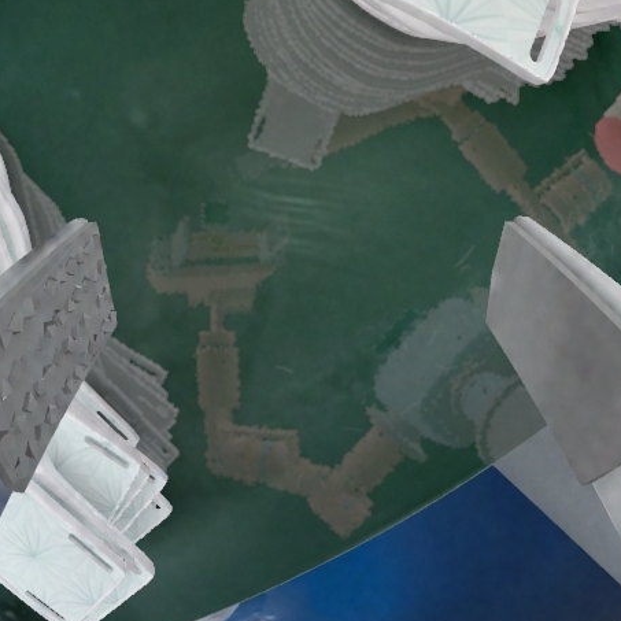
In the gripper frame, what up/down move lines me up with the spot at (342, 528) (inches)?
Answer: 9.6 inches down
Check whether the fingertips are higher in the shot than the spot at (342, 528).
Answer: yes
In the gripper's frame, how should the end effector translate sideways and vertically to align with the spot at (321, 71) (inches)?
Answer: 0.4 inches right and 1.6 inches up
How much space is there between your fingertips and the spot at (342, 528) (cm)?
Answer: 26.4 centimetres
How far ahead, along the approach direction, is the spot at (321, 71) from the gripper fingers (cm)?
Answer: 18.5 centimetres
